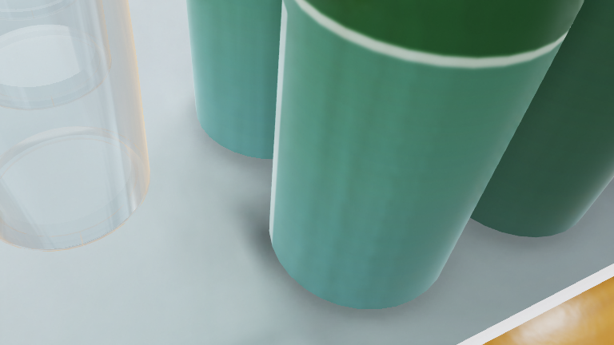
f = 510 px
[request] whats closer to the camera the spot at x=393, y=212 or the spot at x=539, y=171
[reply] That's the spot at x=393, y=212.
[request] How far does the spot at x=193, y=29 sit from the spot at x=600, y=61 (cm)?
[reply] Estimated: 11.6cm.
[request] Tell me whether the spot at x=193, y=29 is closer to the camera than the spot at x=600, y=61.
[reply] no
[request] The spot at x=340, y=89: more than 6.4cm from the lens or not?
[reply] yes
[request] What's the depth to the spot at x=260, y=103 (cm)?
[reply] Roughly 16.8cm.
